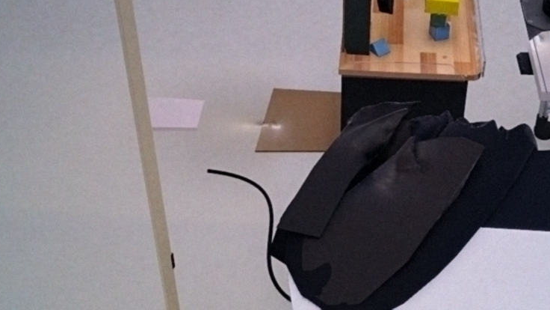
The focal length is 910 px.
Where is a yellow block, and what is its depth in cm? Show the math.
Position in the image: (450, 0)
Endpoints: (425, 2), (459, 5)
Apparent size = sqrt((459 - 425)^2 + (5 - 2)^2) = 34 px
Physical size ≈ 6.1 cm
Depth = focal length * physical size / apparent size = 910 * 6.1 / 34 = 163.3 cm
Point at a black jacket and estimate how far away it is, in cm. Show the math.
Position in the image: (371, 221)
Endpoints: (328, 147), (464, 246)
Apparent size = sqrt((464 - 328)^2 + (246 - 147)^2) = 168 px
Physical size ≈ 26.0 cm
Depth = focal length * physical size / apparent size = 910 * 26.0 / 168 = 140.8 cm
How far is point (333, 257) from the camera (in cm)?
130.7
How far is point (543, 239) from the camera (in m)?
1.35
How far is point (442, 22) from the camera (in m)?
1.66
